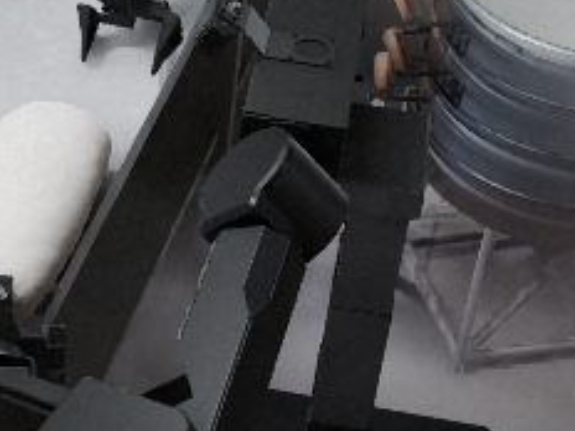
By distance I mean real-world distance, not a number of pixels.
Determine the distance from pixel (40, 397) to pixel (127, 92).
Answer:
Pixel (127, 92) lies at a distance from pixel (40, 397) of about 2.5 ft.
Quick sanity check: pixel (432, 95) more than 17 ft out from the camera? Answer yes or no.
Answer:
no
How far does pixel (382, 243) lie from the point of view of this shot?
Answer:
Pixel (382, 243) sits 6.4 ft from the camera.
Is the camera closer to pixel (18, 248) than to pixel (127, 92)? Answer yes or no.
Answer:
yes
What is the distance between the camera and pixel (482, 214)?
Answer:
The camera sees pixel (482, 214) at a depth of 9.3 ft.
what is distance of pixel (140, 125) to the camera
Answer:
Looking through the camera, pixel (140, 125) is about 7.3 ft away.
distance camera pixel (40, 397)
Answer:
Pixel (40, 397) has a depth from the camera of 5.2 ft.
